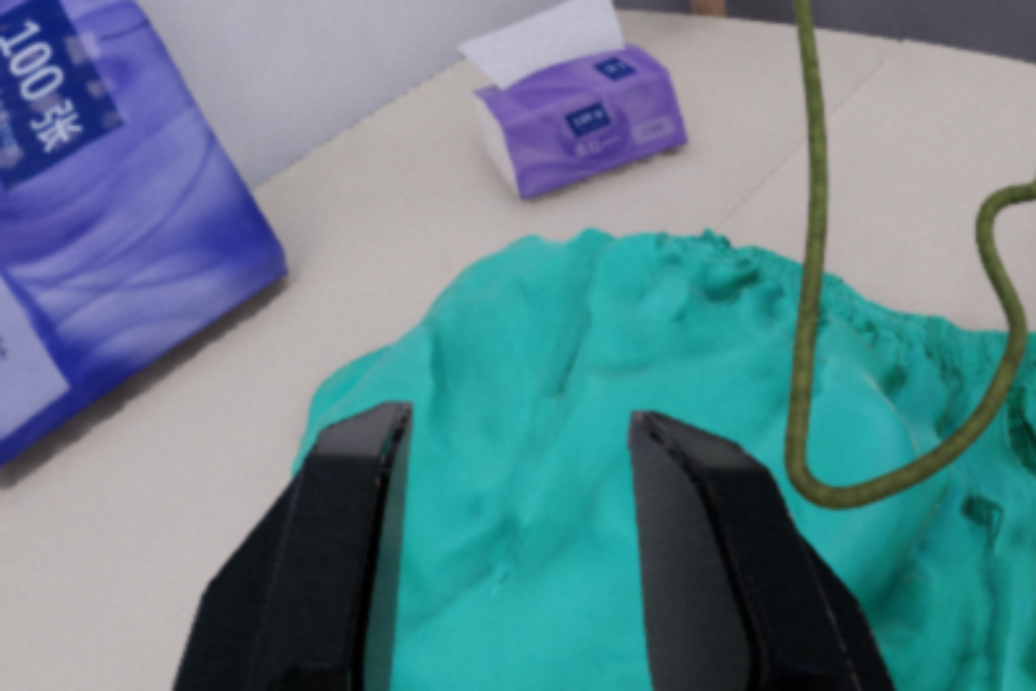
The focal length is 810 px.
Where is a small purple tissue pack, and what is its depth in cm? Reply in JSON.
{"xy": [571, 106], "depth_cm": 49.2}
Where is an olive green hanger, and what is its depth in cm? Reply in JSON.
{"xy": [919, 469], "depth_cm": 12.6}
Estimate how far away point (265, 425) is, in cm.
42.6
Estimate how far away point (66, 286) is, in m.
0.436
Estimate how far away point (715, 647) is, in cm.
6.6
